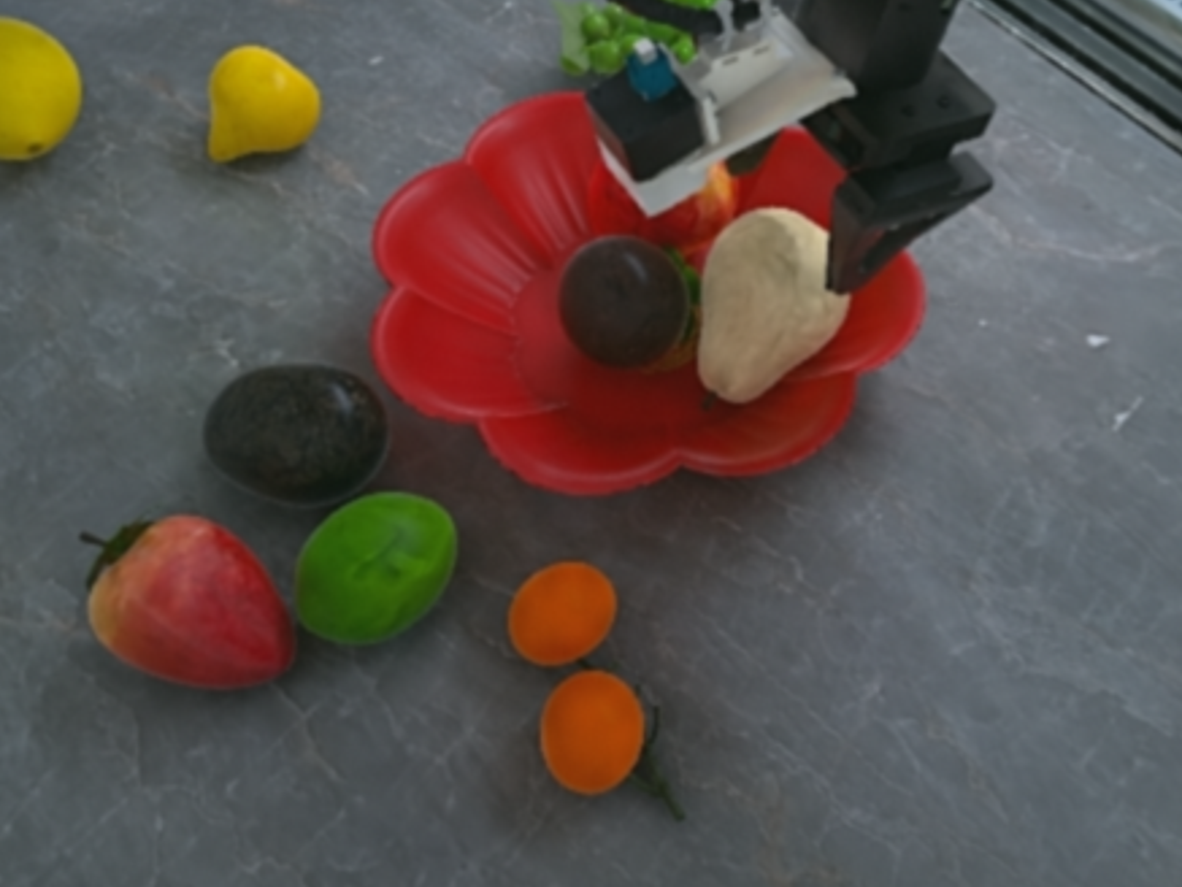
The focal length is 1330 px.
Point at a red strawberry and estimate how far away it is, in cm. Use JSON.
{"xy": [152, 593], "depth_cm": 49.2}
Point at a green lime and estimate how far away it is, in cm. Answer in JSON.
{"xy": [382, 561], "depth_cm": 50.9}
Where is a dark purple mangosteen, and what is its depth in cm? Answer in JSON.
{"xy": [607, 320], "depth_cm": 58.2}
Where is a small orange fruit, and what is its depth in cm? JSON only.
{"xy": [582, 731], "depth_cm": 47.1}
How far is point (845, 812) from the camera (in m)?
0.496
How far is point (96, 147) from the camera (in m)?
0.723
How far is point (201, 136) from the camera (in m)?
0.731
